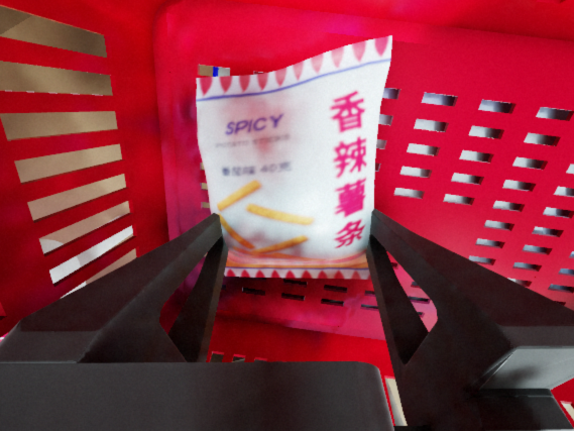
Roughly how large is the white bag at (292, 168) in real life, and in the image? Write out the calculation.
Actual size ≈ 10.7 cm
Opposite edges: (290, 277), (294, 64)
Apparent size = √((294 − 290)² + (277 − 64)²) = 213 px
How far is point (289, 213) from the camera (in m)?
0.089
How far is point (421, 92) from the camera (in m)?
0.103
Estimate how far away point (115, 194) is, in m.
0.099
